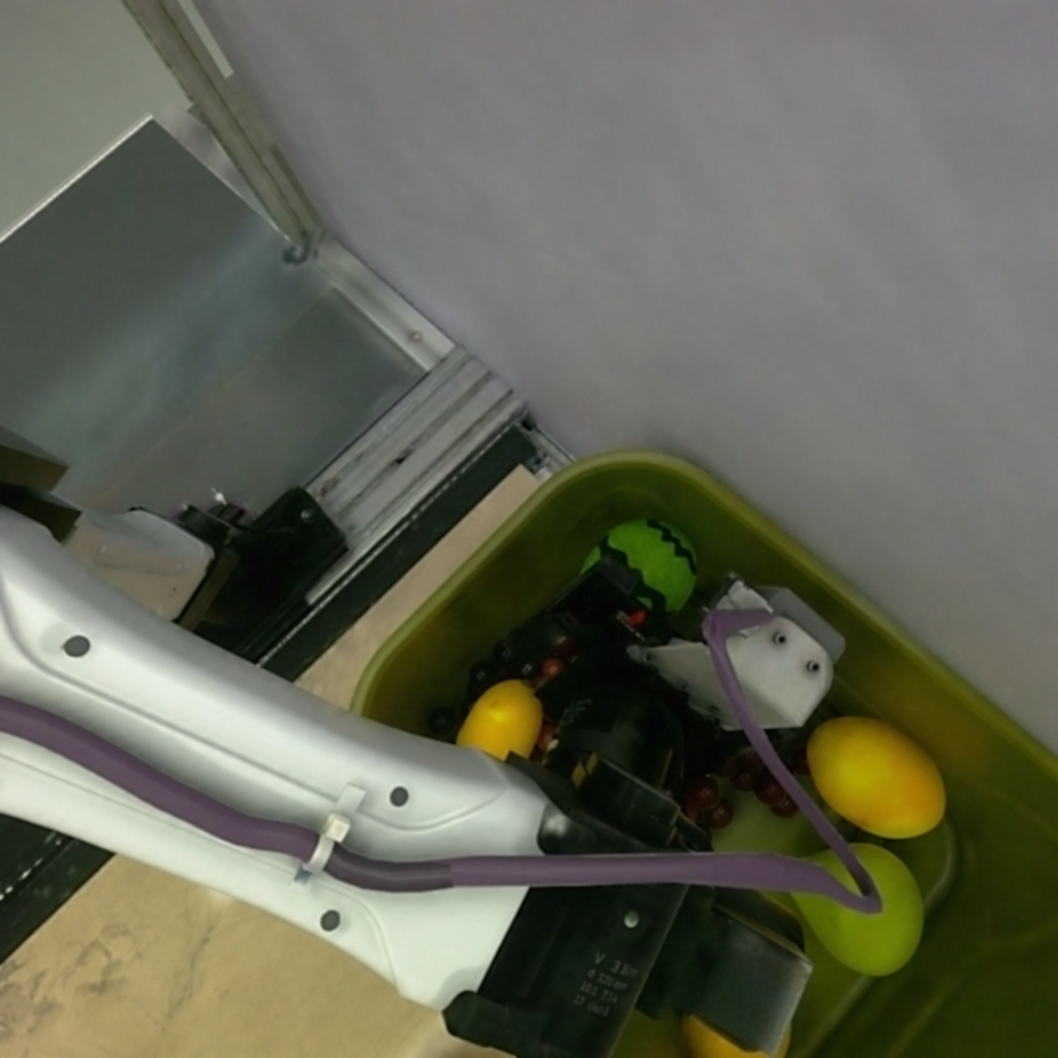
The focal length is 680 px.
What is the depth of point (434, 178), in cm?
39.4
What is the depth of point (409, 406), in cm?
63.7
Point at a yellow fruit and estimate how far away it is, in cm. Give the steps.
Pixel: (910, 799)
Edge pixels: (845, 818), (906, 736)
Apparent size = sqrt((906 - 845)**2 + (818 - 736)**2) = 102 px
Physical size ~ 6.5 cm
Depth = focal length * physical size / apparent size = 680 * 6.5 / 102 = 43.3 cm
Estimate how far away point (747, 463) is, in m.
0.357
